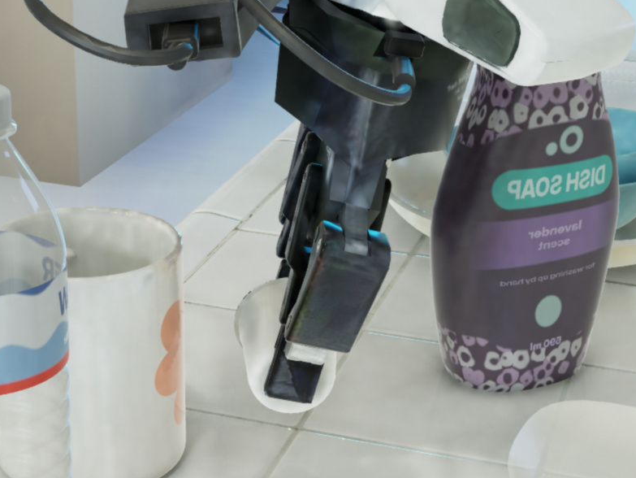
> is the camera less than 0.28 m away from pixel 177,17
Answer yes or no.
No.
> what is distance of the purple soap bottle at pixel 537,222 to the camera
0.668 m.
> Nearer to camera: pixel 60,296, or pixel 290,339?
Pixel 60,296.
